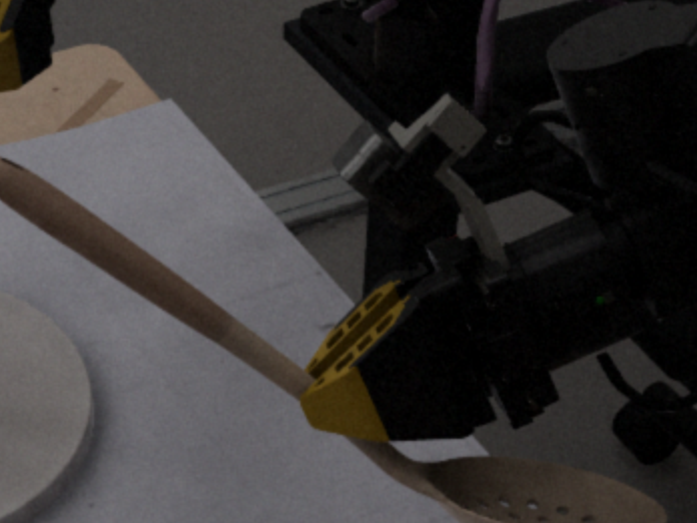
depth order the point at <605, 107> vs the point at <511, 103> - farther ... The point at <511, 103>.
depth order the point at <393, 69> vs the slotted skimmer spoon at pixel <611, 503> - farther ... The point at <393, 69>.
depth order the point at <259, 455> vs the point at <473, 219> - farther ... The point at <259, 455>.
